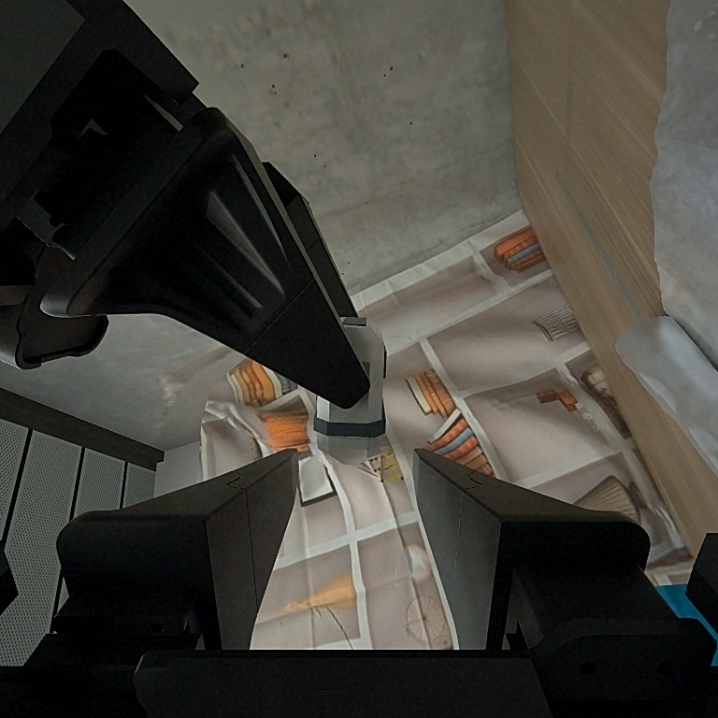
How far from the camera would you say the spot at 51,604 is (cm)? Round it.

It's about 137 cm away.

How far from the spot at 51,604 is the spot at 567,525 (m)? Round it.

Straight line: 1.75 m.

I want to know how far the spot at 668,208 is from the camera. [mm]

The depth is 363 mm.

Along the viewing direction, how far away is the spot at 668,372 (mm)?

Somewhere near 442 mm.

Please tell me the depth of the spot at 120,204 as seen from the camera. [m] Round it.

Close to 0.09 m.

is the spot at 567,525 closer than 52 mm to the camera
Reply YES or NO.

NO

